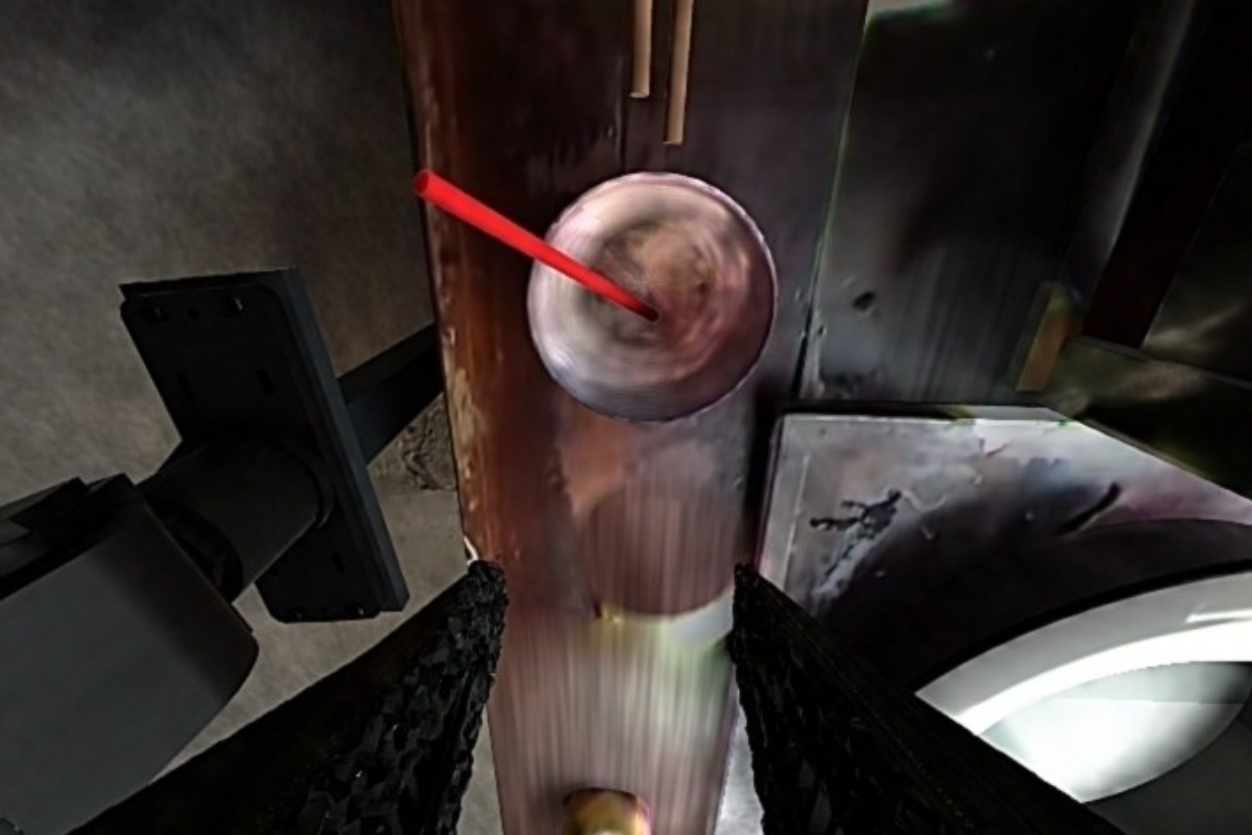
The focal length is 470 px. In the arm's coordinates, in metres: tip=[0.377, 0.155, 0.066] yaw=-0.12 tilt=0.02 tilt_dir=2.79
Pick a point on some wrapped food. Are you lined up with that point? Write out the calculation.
Wrapped food: pixel (612, 830)
Going straight down, the gripper lands at: (624, 391)
Gap right in the image ~ 0.003 m
Gap up in the image ~ -0.377 m
Image right, in the arm's axes = (cos(yaw), sin(yaw)) = (cos(-0.12), sin(-0.12)) = (0.993, -0.120)
Image up, in the arm's axes = (-sin(yaw), cos(yaw)) = (0.120, 0.993)
Move = gap right * image right + gap up * image up = 0.003 * (0.993, -0.120) + (-0.377) * (0.120, 0.993) = (-0.042, -0.375) m
Target = tip + move = (0.377, 0.155) + (-0.042, -0.375) = (0.335, -0.220) m
Distance to move = sqrt((-0.042)**2 + (-0.375)**2) = 0.377 m
Lined up (within 0.02 m)? 0.377 >= 0.02, so no
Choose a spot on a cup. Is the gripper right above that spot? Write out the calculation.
Cup: pixel (653, 332)
Going straight down, the gripper lands at: (624, 391)
Gap right in the image ~ 0.013 m
Gap up in the image ~ 0.015 m
Image right, in the arm's axes = (cos(yaw), sin(yaw)) = (cos(-0.12), sin(-0.12)) = (0.993, -0.120)
Image up, in the arm's axes = (-sin(yaw), cos(yaw)) = (0.120, 0.993)
Move = gap right * image right + gap up * image up = 0.013 * (0.993, -0.120) + 0.015 * (0.120, 0.993) = (0.015, 0.013) m
Target = tip + move = (0.377, 0.155) + (0.015, 0.013) = (0.392, 0.168) m
Distance to move = sqrt(0.015**2 + 0.013**2) = 0.01985 m
Lined up (within 0.02 m)? 0.01985 < 0.02, so yes
